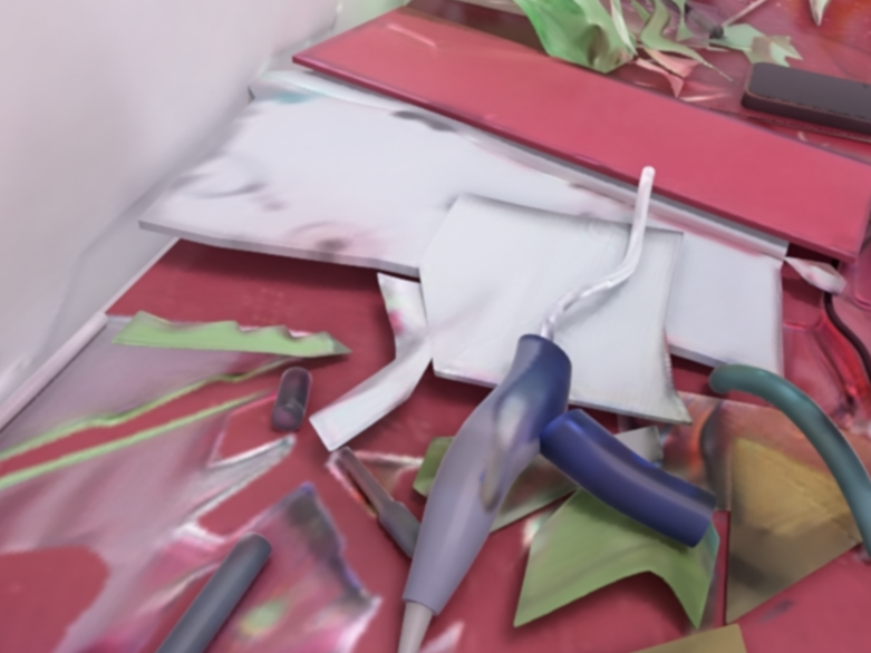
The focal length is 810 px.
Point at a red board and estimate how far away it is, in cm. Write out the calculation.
Pixel: (415, 61)
Edge pixels: (346, 30), (868, 216)
Apparent size = √((868 - 346)² + (216 - 30)²) = 554 px
Real size ≈ 40.1 cm
Depth = focal length × real size / apparent size = 810 × 40.1 / 554 = 58.6 cm
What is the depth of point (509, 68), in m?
0.61
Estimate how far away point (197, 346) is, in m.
0.36
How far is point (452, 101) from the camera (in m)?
0.55
